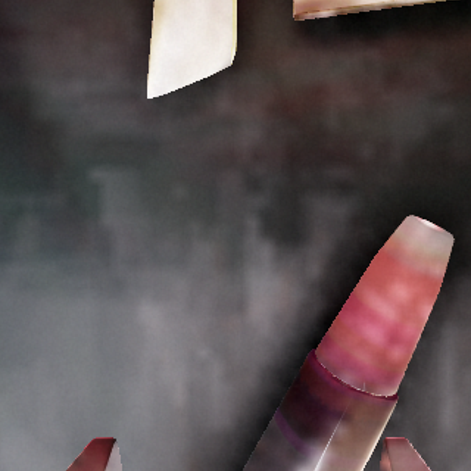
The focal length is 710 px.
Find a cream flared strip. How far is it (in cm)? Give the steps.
Location: (211, 22)
Endpoints: (151, 43), (235, 43)
Apparent size = 235 - 151 = 84 px
Physical size ≈ 1.7 cm
Distance from the camera = focal length · physical size / apparent size = 710 · 1.7 / 84 = 14.4 cm
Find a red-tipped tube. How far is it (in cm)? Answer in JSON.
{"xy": [318, 418], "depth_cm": 14.5}
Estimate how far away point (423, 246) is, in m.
0.138
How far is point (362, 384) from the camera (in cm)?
14.3
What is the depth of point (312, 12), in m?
0.133
